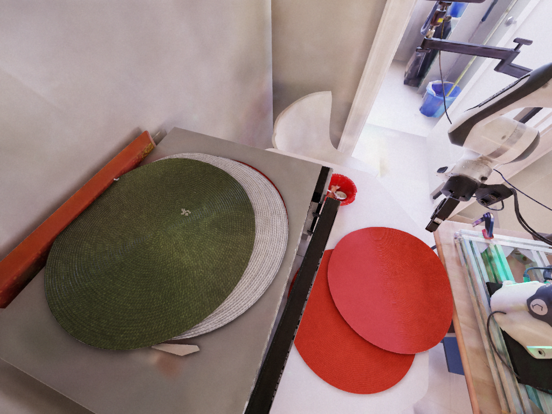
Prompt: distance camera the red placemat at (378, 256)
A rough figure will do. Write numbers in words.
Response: seventy centimetres

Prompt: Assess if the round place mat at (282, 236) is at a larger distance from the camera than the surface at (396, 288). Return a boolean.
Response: false

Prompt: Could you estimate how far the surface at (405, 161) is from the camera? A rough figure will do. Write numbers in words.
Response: one hundred ninety centimetres

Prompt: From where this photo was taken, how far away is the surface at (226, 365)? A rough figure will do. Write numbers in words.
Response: thirty-one centimetres

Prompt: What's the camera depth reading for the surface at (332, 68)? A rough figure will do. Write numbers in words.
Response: one hundred eight centimetres

